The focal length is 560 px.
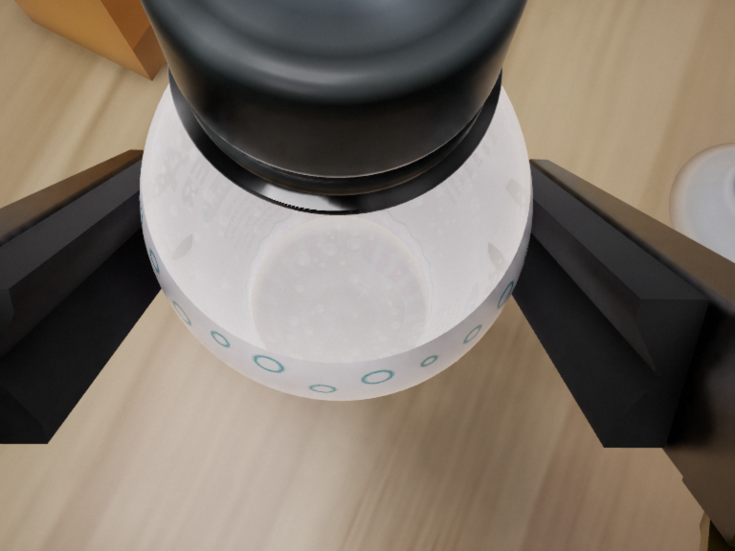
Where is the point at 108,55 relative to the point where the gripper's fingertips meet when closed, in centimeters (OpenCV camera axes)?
(-12.0, -8.8, 14.3)

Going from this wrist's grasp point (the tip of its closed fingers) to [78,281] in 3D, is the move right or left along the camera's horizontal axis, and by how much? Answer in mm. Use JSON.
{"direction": "left", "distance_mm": 35}

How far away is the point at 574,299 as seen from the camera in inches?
3.38

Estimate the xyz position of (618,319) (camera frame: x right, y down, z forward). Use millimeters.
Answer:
(31, 6, 69)

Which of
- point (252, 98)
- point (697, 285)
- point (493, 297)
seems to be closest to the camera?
point (252, 98)

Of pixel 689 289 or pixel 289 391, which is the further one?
pixel 289 391

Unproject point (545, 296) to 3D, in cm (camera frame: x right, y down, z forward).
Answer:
(3.0, 0.3, 9.3)

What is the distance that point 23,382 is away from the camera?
65 millimetres

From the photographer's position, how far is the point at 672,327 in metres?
0.061

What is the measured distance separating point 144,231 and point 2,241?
2.0 centimetres

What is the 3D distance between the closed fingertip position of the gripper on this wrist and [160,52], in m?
0.192

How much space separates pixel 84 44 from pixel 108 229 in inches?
9.57

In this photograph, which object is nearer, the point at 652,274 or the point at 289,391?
the point at 652,274

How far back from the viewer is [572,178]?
106 millimetres

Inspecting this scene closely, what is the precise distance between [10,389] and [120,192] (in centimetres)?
3.9

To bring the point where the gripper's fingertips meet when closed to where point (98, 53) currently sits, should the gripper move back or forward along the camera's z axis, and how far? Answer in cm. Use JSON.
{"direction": "forward", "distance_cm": 14.6}

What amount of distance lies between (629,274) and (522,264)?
25 mm

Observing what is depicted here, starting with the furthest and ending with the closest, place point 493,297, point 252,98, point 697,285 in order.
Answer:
1. point 493,297
2. point 697,285
3. point 252,98

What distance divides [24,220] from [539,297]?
0.257ft

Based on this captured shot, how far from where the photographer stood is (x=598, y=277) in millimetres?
70

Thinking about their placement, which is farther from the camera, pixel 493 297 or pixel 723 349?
pixel 493 297

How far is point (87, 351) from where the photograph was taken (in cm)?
7.7

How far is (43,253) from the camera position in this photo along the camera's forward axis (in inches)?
2.63

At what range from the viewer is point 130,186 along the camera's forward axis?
3.75 inches

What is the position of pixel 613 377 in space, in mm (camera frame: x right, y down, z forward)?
(31, 13, 70)

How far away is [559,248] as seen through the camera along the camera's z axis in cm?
8.5

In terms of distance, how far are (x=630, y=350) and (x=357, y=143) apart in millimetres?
48
